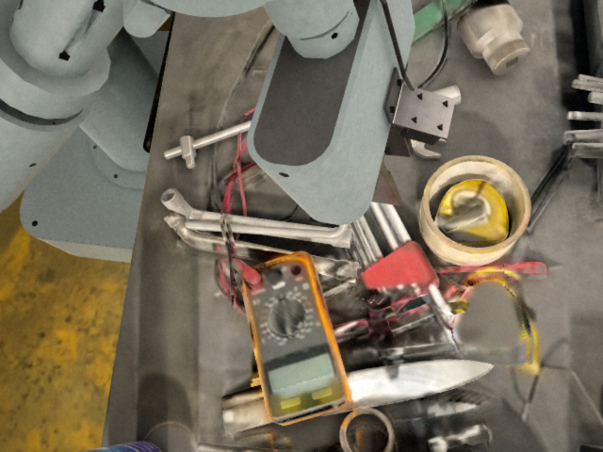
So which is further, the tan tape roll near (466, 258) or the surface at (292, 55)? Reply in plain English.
That's the tan tape roll near (466, 258).

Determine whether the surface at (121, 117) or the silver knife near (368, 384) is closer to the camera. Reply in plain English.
Closer: the silver knife near (368, 384)

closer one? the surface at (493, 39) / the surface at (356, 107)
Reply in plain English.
Going with the surface at (356, 107).

